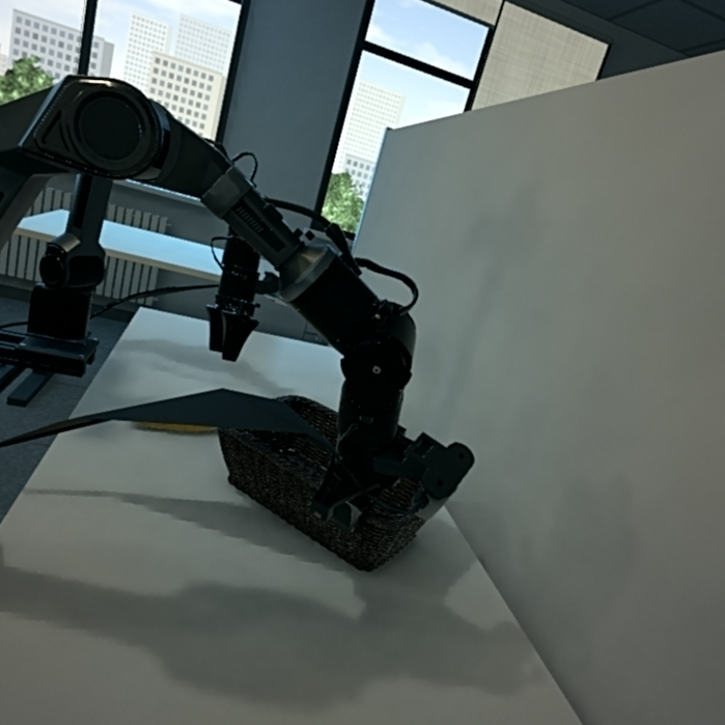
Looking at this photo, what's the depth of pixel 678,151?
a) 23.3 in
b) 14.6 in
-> a)
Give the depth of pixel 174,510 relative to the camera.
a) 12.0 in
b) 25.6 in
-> b)
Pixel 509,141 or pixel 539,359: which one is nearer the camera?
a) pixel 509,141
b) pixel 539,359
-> b)
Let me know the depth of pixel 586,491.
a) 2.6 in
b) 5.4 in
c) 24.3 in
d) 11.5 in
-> c)
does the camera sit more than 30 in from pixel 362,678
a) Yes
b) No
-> b)
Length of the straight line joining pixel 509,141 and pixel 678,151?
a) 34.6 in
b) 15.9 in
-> b)
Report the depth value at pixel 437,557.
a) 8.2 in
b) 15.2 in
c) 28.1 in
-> c)
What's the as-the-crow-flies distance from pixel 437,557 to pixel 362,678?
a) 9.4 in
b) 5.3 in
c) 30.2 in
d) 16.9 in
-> a)
